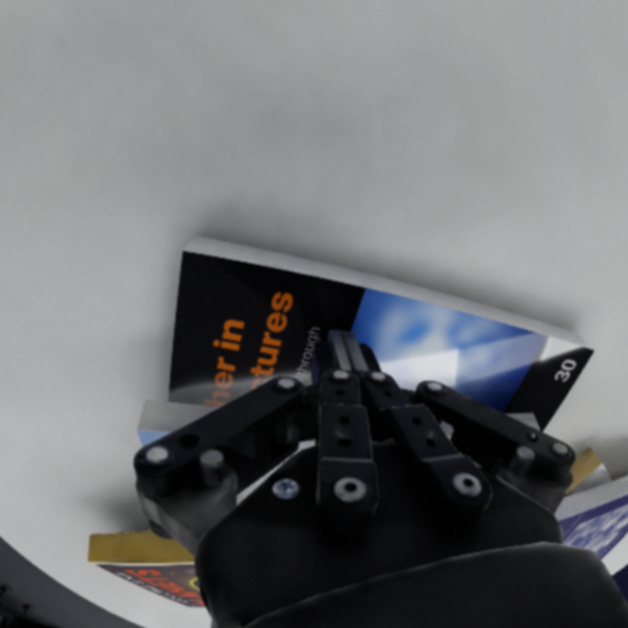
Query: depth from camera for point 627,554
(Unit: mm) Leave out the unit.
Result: 414
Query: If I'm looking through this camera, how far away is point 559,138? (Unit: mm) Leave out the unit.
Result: 158
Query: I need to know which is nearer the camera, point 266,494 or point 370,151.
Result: point 266,494
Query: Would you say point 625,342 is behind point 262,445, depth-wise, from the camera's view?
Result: yes
